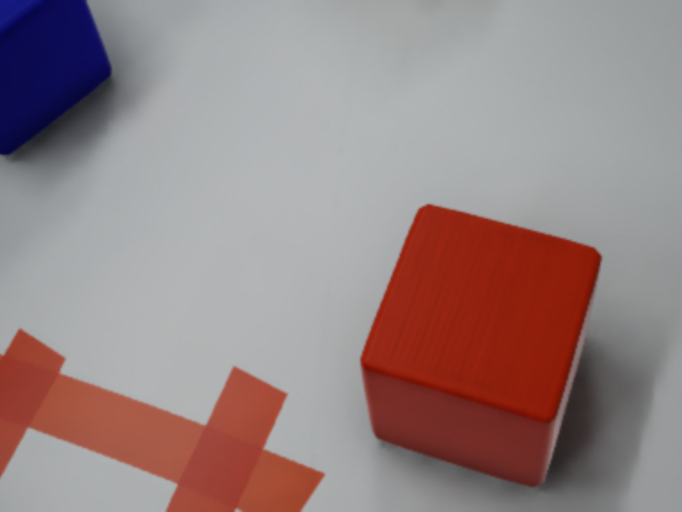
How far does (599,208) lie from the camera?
1.144 ft

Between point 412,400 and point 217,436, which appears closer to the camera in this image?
point 412,400

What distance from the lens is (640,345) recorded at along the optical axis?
1.066ft

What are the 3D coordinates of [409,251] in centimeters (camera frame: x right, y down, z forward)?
(1.7, -0.1, 28.9)

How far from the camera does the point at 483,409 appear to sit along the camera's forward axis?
0.887 ft

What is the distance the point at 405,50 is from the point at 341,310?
0.100 meters

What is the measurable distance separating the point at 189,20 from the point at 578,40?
5.31 inches

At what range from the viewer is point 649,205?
1.141 feet

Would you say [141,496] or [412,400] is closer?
[412,400]

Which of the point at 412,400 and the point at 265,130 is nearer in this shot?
the point at 412,400

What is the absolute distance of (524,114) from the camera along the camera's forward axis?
0.368m

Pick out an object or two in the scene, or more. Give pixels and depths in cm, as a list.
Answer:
- red cube (441, 347): 27.4 cm

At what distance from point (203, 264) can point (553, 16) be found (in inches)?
5.83

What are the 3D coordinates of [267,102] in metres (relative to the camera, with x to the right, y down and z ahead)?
(-0.024, -0.051, 0.379)

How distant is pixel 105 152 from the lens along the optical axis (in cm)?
37.4

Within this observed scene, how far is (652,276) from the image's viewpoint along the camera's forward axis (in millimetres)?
336

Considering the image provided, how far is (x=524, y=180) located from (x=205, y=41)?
122 mm

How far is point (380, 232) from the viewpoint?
35.0 cm
